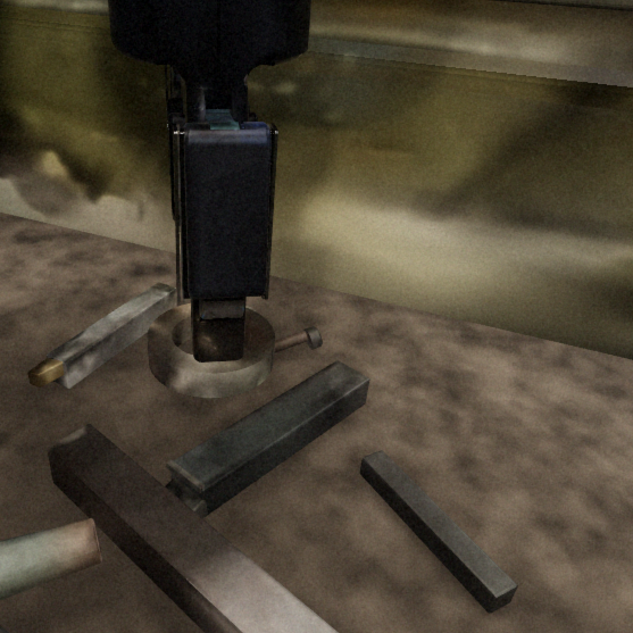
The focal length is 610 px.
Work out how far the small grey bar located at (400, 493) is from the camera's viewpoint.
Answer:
244 mm
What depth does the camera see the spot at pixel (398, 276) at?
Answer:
380 mm
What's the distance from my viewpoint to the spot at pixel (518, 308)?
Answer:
369 mm
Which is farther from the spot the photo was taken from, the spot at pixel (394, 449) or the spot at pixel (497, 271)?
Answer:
the spot at pixel (497, 271)
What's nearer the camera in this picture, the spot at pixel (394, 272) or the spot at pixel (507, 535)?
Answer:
the spot at pixel (507, 535)
